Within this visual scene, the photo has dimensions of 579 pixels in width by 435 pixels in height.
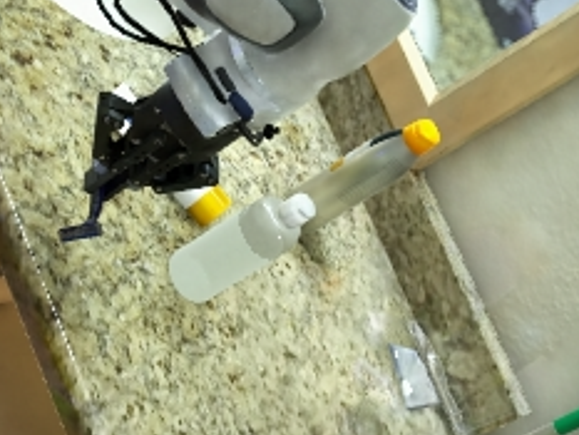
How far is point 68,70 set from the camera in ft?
4.43

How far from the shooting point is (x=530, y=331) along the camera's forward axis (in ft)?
5.04

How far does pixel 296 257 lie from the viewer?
1.49 metres

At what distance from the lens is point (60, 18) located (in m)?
1.38

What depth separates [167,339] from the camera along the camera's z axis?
127.5 centimetres

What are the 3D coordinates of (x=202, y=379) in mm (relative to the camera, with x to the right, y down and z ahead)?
(-82, 152, 1285)

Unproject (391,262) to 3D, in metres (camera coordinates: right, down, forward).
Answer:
(0.121, 0.053, 1.618)

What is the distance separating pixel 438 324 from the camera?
5.197 ft

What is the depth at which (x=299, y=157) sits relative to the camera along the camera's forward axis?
158.1cm

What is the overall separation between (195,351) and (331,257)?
289 millimetres

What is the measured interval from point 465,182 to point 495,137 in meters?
0.06

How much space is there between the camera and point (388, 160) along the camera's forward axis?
1428 millimetres

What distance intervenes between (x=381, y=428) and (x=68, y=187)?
17.14 inches

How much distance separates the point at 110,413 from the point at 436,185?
1.880ft

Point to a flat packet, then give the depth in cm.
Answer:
(413, 379), 153.4 cm

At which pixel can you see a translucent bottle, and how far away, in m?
(217, 259), 1.279 m
